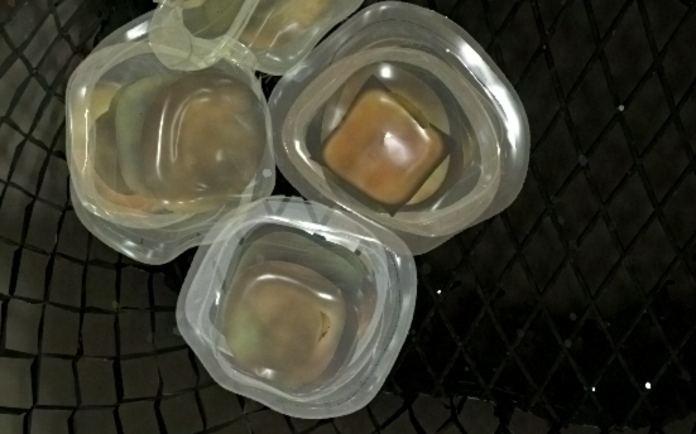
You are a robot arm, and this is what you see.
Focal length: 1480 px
[INFO] range the surface at x=0, y=389 to the surface at x=596, y=430 (cm): 13
[INFO] lens-to-surface at x=5, y=289 distance (cm): 31
[INFO] the surface at x=596, y=430 z distance from camera (cm): 30
